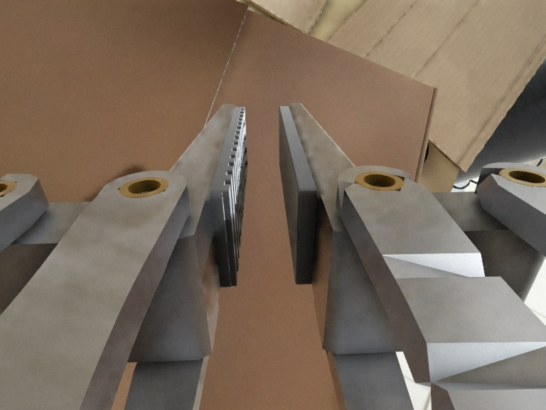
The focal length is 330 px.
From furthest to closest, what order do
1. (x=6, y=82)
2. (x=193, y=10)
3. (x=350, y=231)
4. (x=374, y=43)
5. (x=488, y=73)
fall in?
(x=488, y=73) → (x=374, y=43) → (x=193, y=10) → (x=6, y=82) → (x=350, y=231)

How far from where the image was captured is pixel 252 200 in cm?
15.0

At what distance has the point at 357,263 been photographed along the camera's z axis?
43 millimetres

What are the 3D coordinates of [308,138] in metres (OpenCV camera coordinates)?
(0.008, -0.015, 0.074)

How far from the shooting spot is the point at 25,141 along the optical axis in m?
0.134

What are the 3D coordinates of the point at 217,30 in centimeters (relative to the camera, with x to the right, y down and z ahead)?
(-2.6, -8.3, 15.7)

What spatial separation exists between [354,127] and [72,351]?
0.532 ft

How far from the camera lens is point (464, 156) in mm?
359

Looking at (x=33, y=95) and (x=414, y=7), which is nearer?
(x=33, y=95)

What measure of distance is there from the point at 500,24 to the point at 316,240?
1.595ft

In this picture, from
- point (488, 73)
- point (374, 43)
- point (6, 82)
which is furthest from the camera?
point (488, 73)

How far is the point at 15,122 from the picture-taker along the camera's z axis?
0.135 meters

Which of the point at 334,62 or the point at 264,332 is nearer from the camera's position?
the point at 264,332

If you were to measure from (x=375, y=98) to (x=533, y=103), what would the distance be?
0.587m

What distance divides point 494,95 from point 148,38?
38.8cm

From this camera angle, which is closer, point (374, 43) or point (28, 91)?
point (28, 91)

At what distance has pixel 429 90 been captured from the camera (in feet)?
0.586

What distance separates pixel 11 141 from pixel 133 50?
0.205ft

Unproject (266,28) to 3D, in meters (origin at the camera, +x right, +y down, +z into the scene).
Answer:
(-0.003, -0.088, 0.165)

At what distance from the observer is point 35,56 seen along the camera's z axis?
14.0 centimetres

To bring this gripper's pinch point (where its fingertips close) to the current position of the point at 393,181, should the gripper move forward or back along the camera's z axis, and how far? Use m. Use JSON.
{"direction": "back", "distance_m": 0.068}

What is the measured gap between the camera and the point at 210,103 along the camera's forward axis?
151 millimetres

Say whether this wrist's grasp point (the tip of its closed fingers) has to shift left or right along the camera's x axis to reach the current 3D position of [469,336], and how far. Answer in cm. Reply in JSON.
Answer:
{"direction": "right", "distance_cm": 1.6}

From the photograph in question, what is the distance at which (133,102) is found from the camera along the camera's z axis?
0.474ft

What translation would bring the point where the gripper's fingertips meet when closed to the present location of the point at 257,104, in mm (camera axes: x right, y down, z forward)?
(-4, -25, 47)

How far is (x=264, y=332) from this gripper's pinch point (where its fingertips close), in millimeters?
83

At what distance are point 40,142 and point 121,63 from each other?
4.8 cm
